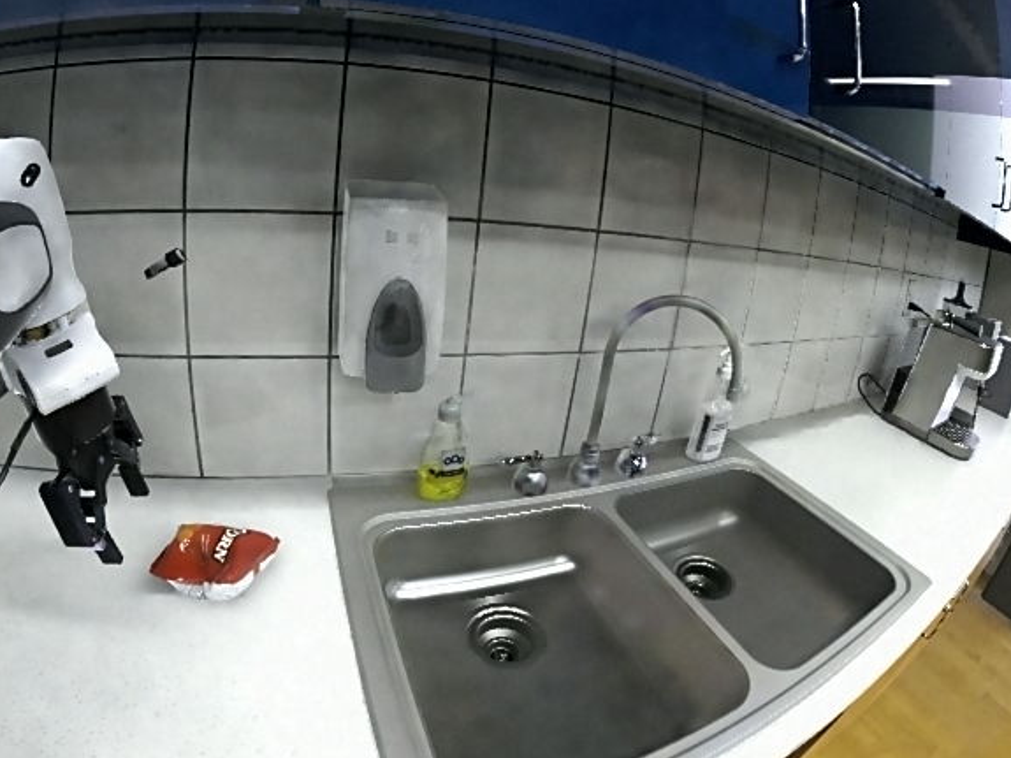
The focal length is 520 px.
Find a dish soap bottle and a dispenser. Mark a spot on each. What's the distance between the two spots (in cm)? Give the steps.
Dish soap bottle: pixel (450, 454), depth ≈ 70.8 cm
Dispenser: pixel (398, 322), depth ≈ 61.1 cm
Difference in the image plane ≈ 20.0 cm
Depth difference = 70.8 - 61.1 = 9.7 cm
Distance = √(difference in the image plane² + depth difference²) = √(20.0² + 9.7²) = 22.2 cm
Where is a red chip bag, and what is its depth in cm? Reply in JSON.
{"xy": [225, 551], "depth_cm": 49.7}
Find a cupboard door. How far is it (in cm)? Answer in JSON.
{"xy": [967, 178], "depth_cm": 54.1}
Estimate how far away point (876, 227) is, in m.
1.01
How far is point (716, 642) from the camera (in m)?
0.46
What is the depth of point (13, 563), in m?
0.44
